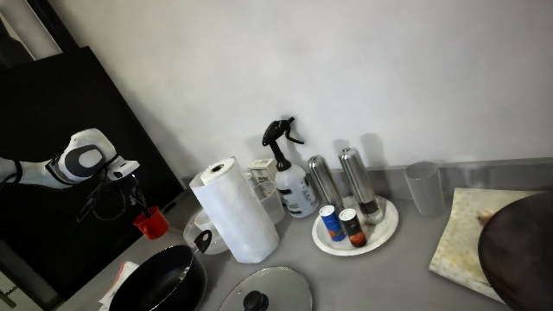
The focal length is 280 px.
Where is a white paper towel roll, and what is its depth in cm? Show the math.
Pixel: (250, 228)
Edge pixels: (209, 166), (265, 258)
Size in pixels = sqrt((265 - 209)**2 + (258 - 166)**2) = 108 px
Physical size ~ 30.4 cm
Distance = focal length * physical size / size in pixels = 280 * 30.4 / 108 = 78.8 cm
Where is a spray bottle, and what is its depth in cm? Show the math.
Pixel: (296, 196)
Edge pixels: (285, 170), (308, 214)
Size in pixels = sqrt((308 - 285)**2 + (214 - 170)**2) = 50 px
Physical size ~ 16.1 cm
Distance = focal length * physical size / size in pixels = 280 * 16.1 / 50 = 90.2 cm
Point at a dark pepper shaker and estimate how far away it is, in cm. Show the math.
Pixel: (352, 224)
Edge pixels: (345, 209), (361, 246)
Size in pixels = sqrt((361 - 345)**2 + (246 - 209)**2) = 40 px
Physical size ~ 9.8 cm
Distance = focal length * physical size / size in pixels = 280 * 9.8 / 40 = 68.6 cm
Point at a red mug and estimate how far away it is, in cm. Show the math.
Pixel: (155, 225)
Edge pixels: (143, 233), (161, 214)
Size in pixels = sqrt((161 - 143)**2 + (233 - 214)**2) = 26 px
Physical size ~ 8.3 cm
Distance = focal length * physical size / size in pixels = 280 * 8.3 / 26 = 89.4 cm
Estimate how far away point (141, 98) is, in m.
1.256
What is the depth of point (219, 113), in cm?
101.1
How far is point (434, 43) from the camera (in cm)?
53.2
